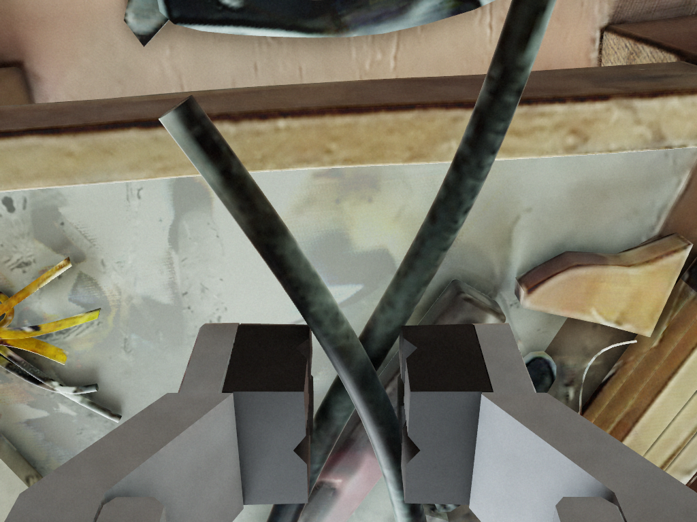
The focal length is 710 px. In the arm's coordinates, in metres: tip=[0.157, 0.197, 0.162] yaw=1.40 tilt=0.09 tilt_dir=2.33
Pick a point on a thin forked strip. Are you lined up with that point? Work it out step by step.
Thin forked strip: at (38, 377)
Going straight down, the gripper lands at: (330, 157)
Error right in the image: about -0.151 m
Error up in the image: about -0.151 m
Image right, in the arm's axes = (cos(yaw), sin(yaw)) = (cos(1.40), sin(1.40)) = (0.170, 0.985)
Image up, in the arm's axes = (-sin(yaw), cos(yaw)) = (-0.985, 0.170)
Move = error right * image right + error up * image up = -0.151 * (0.170, 0.985) + (-0.151) * (-0.985, 0.170) = (0.123, -0.174) m
Goal = tip + move = (0.157, 0.197) + (0.123, -0.174) = (0.280, 0.023) m
Distance to move = sqrt(0.123^2 + (-0.174)^2) = 0.213 m
Lined up (within 0.02 m)? 0.213 >= 0.02, so no
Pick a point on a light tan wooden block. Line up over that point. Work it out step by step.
Light tan wooden block: at (633, 285)
Going straight down, the gripper lands at: (330, 157)
Error right in the image: about 0.154 m
Error up in the image: about -0.099 m
Image right, in the arm's axes = (cos(yaw), sin(yaw)) = (cos(1.40), sin(1.40)) = (0.170, 0.985)
Image up, in the arm's axes = (-sin(yaw), cos(yaw)) = (-0.985, 0.170)
Move = error right * image right + error up * image up = 0.154 * (0.170, 0.985) + (-0.099) * (-0.985, 0.170) = (0.124, 0.135) m
Goal = tip + move = (0.157, 0.197) + (0.124, 0.135) = (0.281, 0.332) m
Distance to move = sqrt(0.124^2 + 0.135^2) = 0.183 m
Lined up already (within 0.02 m)? 0.183 >= 0.02, so no
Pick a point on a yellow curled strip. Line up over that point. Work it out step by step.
Yellow curled strip: at (38, 346)
Going straight down, the gripper lands at: (330, 157)
Error right in the image: about -0.144 m
Error up in the image: about -0.127 m
Image right, in the arm's axes = (cos(yaw), sin(yaw)) = (cos(1.40), sin(1.40)) = (0.170, 0.985)
Image up, in the arm's axes = (-sin(yaw), cos(yaw)) = (-0.985, 0.170)
Move = error right * image right + error up * image up = -0.144 * (0.170, 0.985) + (-0.127) * (-0.985, 0.170) = (0.101, -0.163) m
Goal = tip + move = (0.157, 0.197) + (0.101, -0.163) = (0.258, 0.034) m
Distance to move = sqrt(0.101^2 + (-0.163)^2) = 0.192 m
Lined up already (within 0.02 m)? 0.192 >= 0.02, so no
